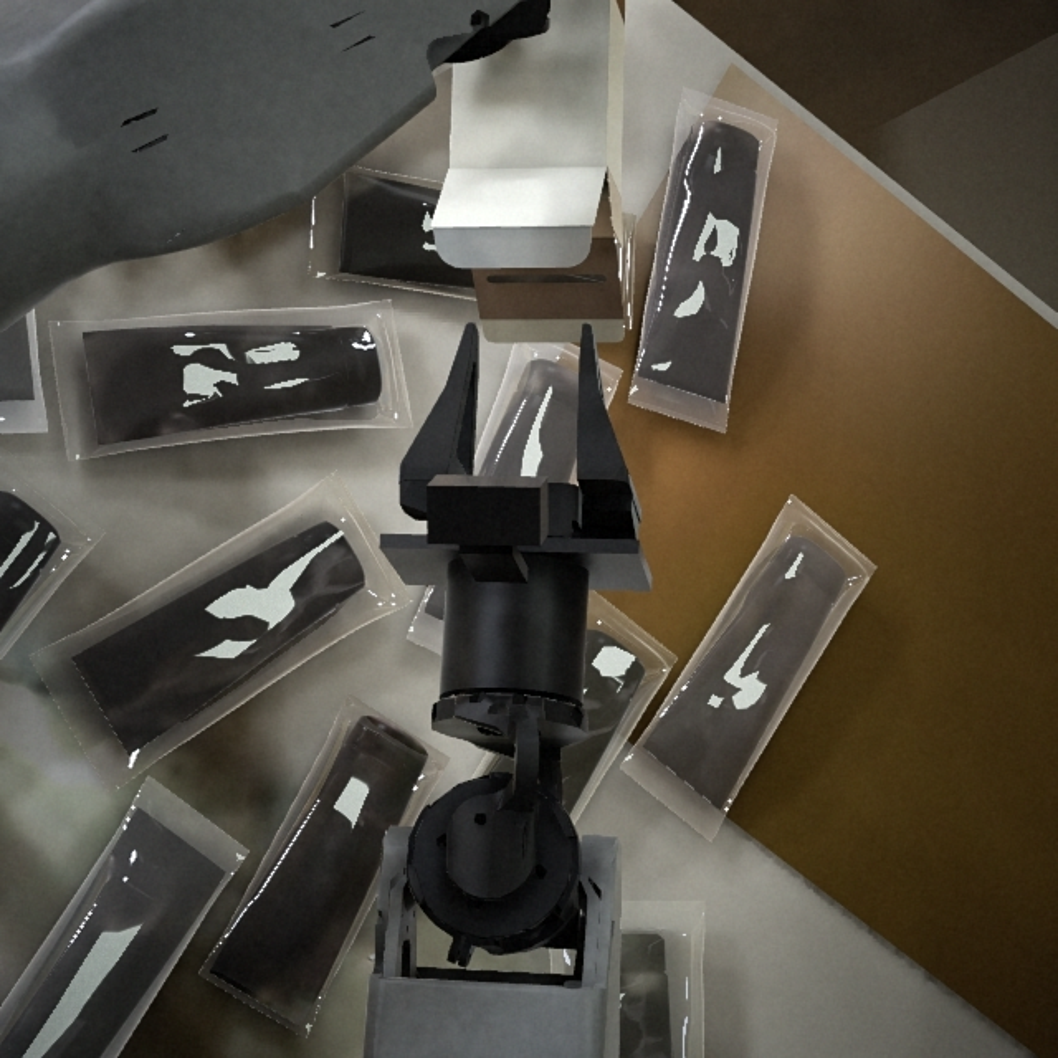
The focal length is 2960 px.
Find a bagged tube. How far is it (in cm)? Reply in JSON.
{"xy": [293, 576], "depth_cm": 132.0}
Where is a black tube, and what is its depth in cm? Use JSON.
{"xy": [346, 822], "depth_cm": 131.3}
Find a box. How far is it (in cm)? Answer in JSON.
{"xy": [506, 214], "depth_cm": 113.8}
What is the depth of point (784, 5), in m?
2.045
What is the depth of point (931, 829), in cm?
148.1
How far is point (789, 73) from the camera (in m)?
2.109
